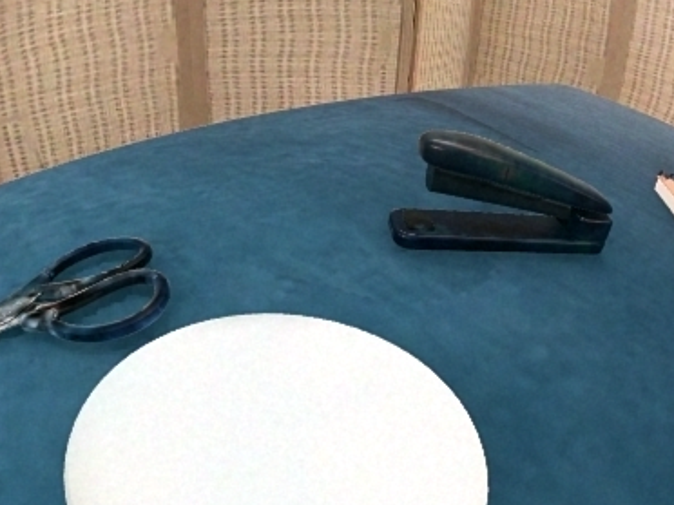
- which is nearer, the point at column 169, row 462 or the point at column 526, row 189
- The point at column 169, row 462
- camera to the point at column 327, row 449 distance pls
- 65 millimetres
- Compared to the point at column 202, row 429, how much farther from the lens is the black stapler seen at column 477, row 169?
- 113 millimetres
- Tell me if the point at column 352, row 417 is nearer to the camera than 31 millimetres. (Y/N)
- N
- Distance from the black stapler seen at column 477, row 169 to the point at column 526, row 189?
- 30 millimetres
